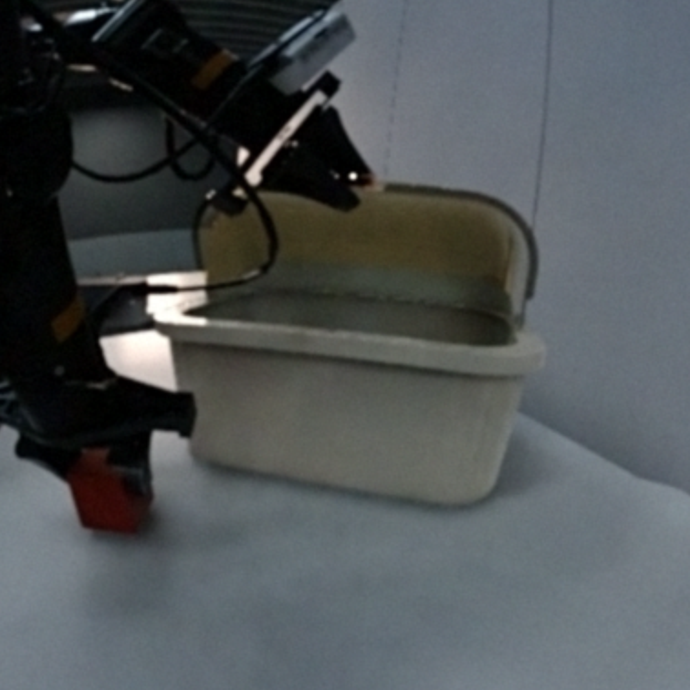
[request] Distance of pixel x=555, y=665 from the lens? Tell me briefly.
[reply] Roughly 158mm.
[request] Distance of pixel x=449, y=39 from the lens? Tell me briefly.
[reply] Roughly 638mm.
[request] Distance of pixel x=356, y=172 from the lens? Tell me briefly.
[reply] Roughly 335mm.
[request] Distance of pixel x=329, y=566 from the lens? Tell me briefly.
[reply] Roughly 247mm.
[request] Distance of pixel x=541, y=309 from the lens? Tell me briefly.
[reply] Roughly 522mm.
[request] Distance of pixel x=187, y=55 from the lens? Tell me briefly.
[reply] Roughly 240mm.
